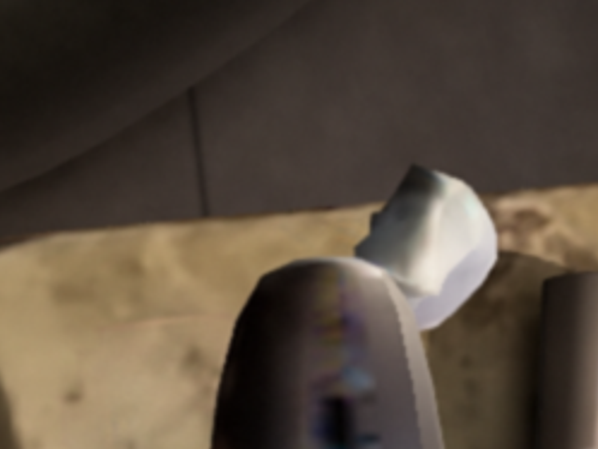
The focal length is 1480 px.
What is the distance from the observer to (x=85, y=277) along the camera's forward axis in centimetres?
20.4

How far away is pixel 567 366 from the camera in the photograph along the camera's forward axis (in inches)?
7.52

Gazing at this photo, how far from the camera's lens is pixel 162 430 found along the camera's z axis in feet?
0.66

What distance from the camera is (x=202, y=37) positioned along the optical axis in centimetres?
68.1

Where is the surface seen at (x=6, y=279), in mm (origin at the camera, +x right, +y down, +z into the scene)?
(-40, 8, 203)

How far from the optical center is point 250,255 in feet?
0.68

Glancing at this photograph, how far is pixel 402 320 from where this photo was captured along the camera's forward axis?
0.15m

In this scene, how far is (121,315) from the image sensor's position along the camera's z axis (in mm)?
204

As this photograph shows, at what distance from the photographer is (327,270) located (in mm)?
145

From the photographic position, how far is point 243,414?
140 millimetres

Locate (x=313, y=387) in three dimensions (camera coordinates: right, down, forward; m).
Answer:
(0.001, 0.015, 0.138)

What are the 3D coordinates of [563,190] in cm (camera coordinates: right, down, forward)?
(3.7, -0.5, 21.1)
